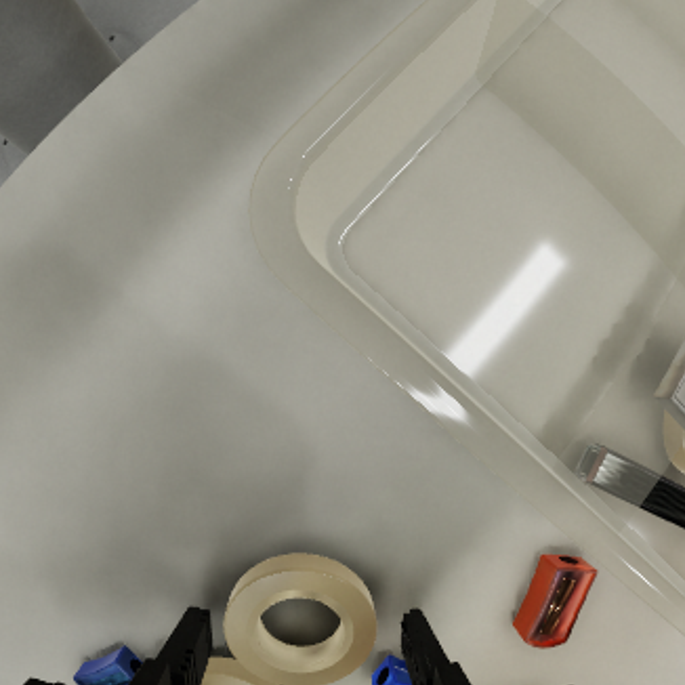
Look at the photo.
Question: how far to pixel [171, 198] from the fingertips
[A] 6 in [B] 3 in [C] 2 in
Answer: A

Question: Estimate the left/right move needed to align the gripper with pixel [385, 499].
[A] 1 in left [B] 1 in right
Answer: B

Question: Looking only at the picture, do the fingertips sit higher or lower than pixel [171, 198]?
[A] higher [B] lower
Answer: B

